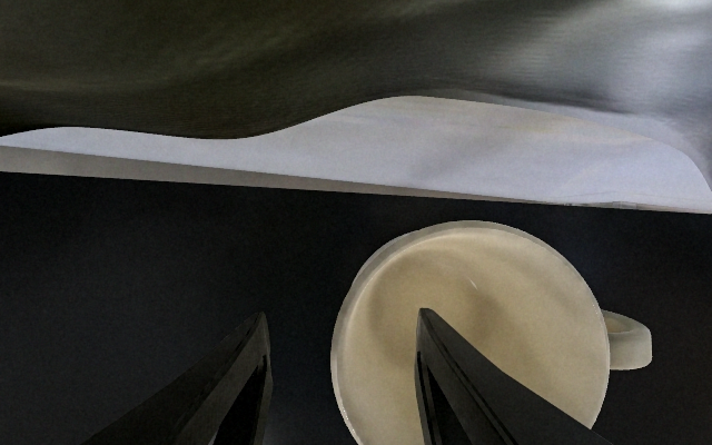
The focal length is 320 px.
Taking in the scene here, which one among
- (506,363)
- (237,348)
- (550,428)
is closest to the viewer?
(550,428)

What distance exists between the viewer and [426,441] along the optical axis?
82mm

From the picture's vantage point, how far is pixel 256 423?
3.15 inches

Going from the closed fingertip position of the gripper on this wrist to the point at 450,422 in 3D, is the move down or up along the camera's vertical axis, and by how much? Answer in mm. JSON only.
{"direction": "down", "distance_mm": 18}

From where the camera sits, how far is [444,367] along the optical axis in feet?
0.23

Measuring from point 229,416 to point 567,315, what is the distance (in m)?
0.11

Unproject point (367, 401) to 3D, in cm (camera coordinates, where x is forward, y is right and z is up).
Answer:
(11.7, 0.4, -6.6)

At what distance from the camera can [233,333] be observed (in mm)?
82

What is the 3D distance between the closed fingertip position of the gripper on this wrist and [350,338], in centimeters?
2.6

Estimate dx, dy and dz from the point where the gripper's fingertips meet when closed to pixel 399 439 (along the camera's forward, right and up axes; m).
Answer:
(0.017, 0.020, -0.045)

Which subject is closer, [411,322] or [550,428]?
[550,428]

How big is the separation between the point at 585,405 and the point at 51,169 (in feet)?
3.99

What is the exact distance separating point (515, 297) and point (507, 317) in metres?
0.01

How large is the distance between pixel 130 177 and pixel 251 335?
1.01 meters

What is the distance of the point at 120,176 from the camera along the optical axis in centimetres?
88.0

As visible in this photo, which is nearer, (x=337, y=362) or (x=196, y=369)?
(x=196, y=369)

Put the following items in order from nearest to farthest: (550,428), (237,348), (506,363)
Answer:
(550,428), (237,348), (506,363)

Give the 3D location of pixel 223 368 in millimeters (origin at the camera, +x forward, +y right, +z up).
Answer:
(65, -27, -30)

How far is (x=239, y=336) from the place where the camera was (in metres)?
0.08

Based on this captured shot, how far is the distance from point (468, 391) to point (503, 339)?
10.6 centimetres

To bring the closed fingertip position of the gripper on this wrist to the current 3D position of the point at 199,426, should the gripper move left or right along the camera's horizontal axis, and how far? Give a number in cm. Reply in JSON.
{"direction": "left", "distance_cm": 2.2}

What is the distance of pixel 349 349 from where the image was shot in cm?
11.7

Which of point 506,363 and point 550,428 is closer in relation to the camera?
point 550,428

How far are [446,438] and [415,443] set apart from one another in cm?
4.8

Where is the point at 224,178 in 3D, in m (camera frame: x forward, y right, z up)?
(0.882, -0.365, 0.122)

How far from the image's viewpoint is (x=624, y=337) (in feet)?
0.35

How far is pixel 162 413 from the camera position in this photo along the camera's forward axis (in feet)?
0.17
